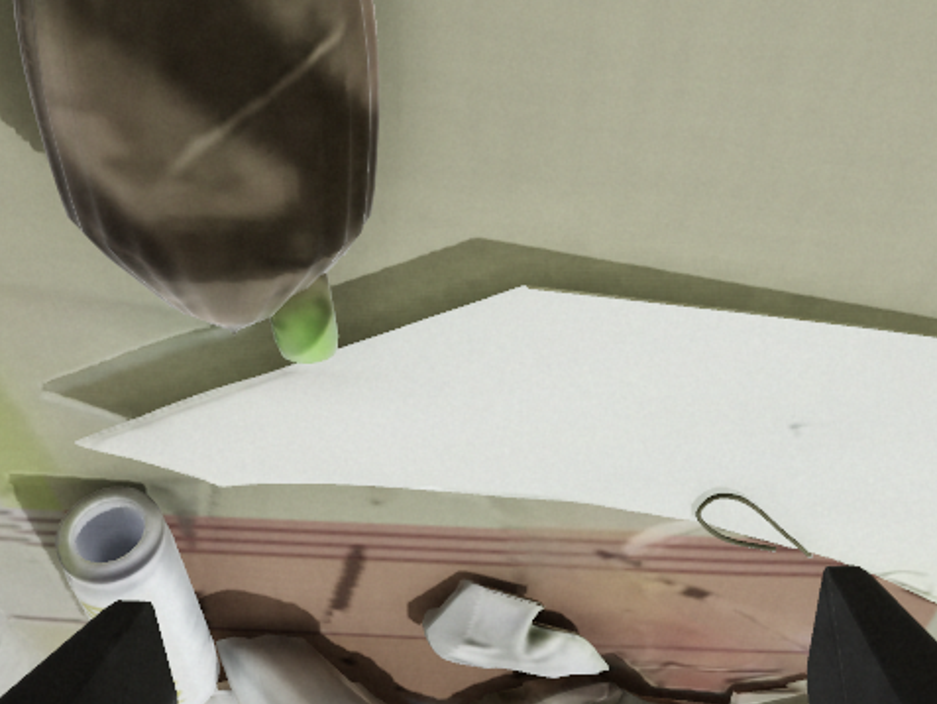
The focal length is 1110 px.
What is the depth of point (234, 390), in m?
0.165
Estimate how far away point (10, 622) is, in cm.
25.3
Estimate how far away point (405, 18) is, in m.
0.126
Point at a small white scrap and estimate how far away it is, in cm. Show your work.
Position in the image: (472, 618)
Opposite edges: (426, 610), (606, 664)
Size in the image = √((606 - 426)² + (664 - 610)²) = 188 px
Actual size ≈ 4.1 cm
Depth = focal length × actual size / size in the image = 1110 × 4.1 / 188 = 24.2 cm
